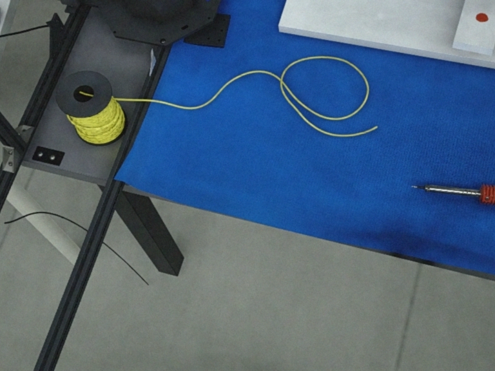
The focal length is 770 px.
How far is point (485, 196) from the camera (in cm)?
100.4
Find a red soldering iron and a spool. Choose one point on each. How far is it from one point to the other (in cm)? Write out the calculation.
Red soldering iron: pixel (492, 196), depth ≈ 100.5 cm
Spool: pixel (95, 128), depth ≈ 110.0 cm
Offset in the image plane ≈ 54.5 cm
Depth offset = 110.0 - 100.5 = 9.5 cm
Distance = √(offset in the image plane² + depth offset²) = √(54.5² + 9.5²) = 55.3 cm
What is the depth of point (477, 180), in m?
1.040
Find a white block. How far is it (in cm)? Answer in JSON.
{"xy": [472, 26], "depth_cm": 107.0}
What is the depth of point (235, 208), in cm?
107.2
